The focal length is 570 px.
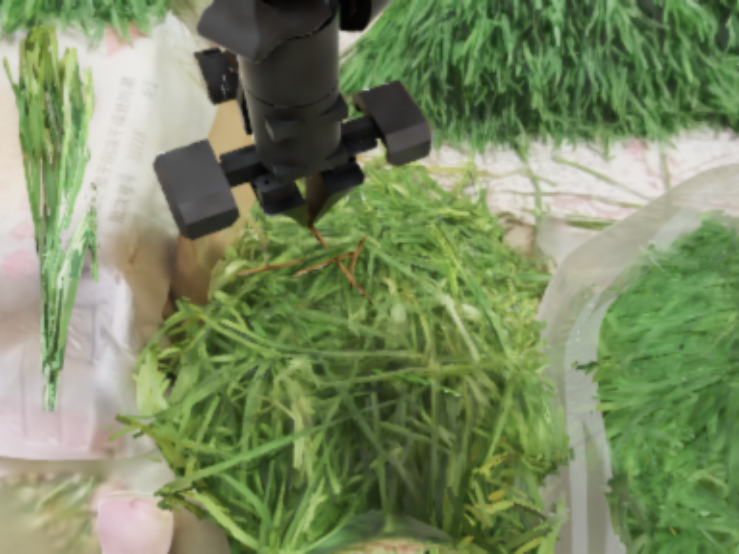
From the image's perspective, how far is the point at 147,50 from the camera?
0.604 meters

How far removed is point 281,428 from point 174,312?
0.151 metres

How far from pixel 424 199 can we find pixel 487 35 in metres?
0.275

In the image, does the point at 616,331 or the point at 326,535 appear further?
the point at 616,331

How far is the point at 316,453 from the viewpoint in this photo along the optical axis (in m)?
0.531

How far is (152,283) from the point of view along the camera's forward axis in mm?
501

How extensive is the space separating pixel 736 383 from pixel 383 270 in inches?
16.83

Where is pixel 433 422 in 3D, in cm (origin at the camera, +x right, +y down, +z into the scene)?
(6.0, 13.4, 52.6)

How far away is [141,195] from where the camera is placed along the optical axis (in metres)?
0.520

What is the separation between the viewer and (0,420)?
1.813 feet

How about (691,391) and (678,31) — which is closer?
(691,391)

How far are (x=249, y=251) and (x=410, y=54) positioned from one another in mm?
487

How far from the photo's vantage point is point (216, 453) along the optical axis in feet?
1.712

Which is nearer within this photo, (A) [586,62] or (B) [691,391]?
(B) [691,391]

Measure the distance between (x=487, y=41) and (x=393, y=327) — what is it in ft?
1.835

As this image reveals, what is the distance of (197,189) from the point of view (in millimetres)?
363

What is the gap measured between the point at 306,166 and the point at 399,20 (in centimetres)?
75.6

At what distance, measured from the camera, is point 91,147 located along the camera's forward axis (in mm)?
529

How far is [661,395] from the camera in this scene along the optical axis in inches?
25.11

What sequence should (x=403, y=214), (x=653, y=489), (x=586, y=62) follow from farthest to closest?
(x=586, y=62), (x=403, y=214), (x=653, y=489)

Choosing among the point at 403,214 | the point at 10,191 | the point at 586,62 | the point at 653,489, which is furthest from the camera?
the point at 586,62

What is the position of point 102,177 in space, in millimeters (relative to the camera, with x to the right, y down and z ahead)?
(-232, -86, 509)

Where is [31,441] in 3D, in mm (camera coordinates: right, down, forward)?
(-325, 159, 567)
